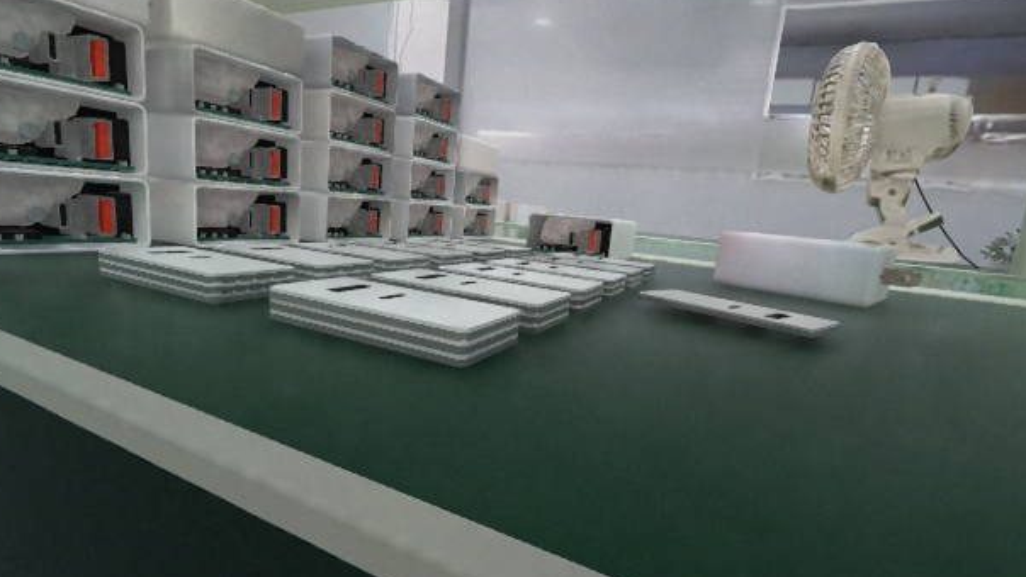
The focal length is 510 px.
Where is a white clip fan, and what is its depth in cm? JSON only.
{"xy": [907, 131], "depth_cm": 73.0}
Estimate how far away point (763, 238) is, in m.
0.229
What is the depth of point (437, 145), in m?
0.351
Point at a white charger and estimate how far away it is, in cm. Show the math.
Location: (865, 285)
Endpoints: (815, 300), (821, 239)
Span in pixels = sqrt((821 - 815)^2 + (300 - 239)^2) = 61 px
Actual span: about 2.6 cm
Depth = focal length * actual span / span in pixels = 510 * 2.6 / 61 = 21.7 cm
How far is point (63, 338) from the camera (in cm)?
8.5
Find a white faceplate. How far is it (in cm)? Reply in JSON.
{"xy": [705, 304], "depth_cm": 15.0}
